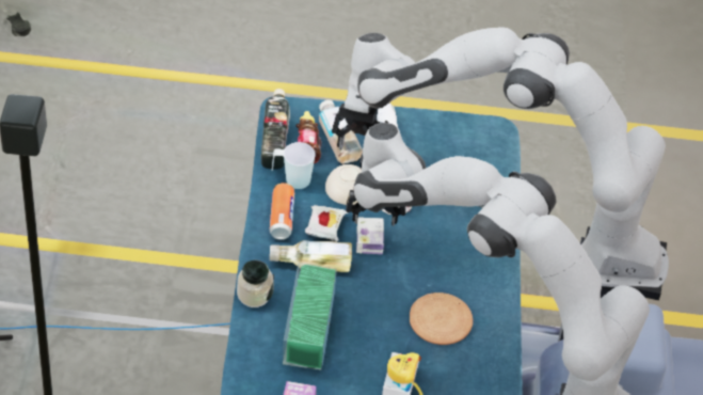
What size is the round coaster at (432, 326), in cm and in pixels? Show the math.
Physical size ≈ 15.3 cm
Edges: (409, 318), (472, 318)
Size in pixels = 472 − 409 = 63 px
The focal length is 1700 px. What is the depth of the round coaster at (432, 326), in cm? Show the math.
Depth = focal length × physical size / size in pixels = 1700 × 15.3 / 63 = 412.9 cm
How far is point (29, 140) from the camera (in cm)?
276.9
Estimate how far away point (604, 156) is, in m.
3.973
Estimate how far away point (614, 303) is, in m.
3.692
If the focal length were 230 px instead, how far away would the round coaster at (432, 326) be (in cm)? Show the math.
Depth = focal length × physical size / size in pixels = 230 × 15.3 / 63 = 55.9 cm
